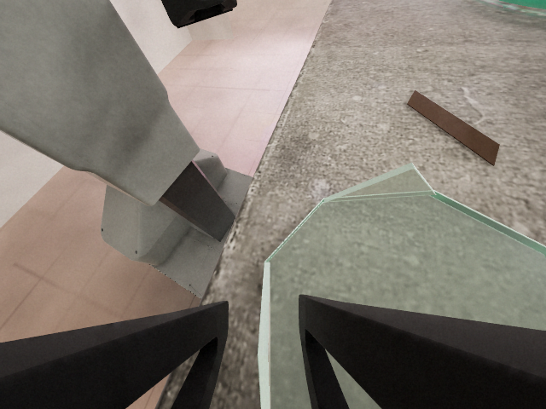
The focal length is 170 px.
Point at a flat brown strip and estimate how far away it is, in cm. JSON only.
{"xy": [426, 107], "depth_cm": 14.1}
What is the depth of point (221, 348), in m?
0.065
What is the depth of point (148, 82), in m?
0.264
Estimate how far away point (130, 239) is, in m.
0.554
